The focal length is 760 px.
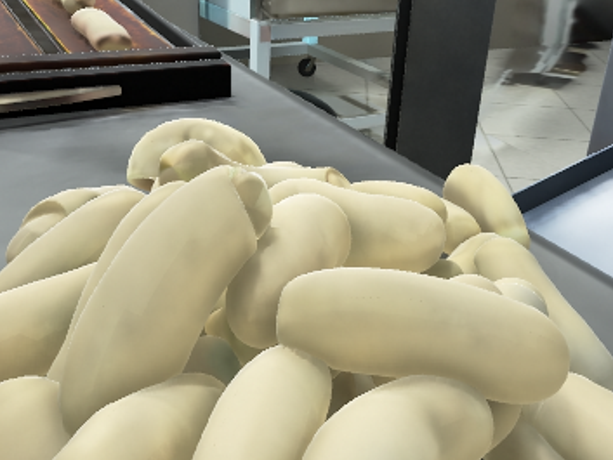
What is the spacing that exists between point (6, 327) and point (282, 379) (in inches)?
3.49

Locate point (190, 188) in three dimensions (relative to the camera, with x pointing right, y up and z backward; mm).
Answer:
(-33, 12, -216)

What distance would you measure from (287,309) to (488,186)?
241 mm

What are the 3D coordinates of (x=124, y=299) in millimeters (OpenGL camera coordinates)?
(-46, -18, -196)

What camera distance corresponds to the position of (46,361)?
232mm

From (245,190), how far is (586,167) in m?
0.382

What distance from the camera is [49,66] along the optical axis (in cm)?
59.1

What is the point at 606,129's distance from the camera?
63.9 centimetres

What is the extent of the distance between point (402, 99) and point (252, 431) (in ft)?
2.708

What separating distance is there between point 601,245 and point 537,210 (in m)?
0.059

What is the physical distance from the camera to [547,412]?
239 mm

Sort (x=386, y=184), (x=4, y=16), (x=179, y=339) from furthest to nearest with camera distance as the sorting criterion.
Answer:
1. (x=4, y=16)
2. (x=386, y=184)
3. (x=179, y=339)

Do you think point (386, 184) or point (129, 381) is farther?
point (386, 184)

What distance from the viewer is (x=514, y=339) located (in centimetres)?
19.9

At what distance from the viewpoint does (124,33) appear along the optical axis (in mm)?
652

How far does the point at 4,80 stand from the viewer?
22.08 inches

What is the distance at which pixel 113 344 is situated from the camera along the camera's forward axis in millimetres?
193

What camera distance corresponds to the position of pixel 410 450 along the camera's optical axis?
170mm

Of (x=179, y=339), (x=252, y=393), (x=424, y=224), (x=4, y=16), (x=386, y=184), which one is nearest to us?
(x=252, y=393)

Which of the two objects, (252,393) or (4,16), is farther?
(4,16)

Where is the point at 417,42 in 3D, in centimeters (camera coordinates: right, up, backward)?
(13.5, 22.8, -92.0)

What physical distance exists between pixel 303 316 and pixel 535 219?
357 mm
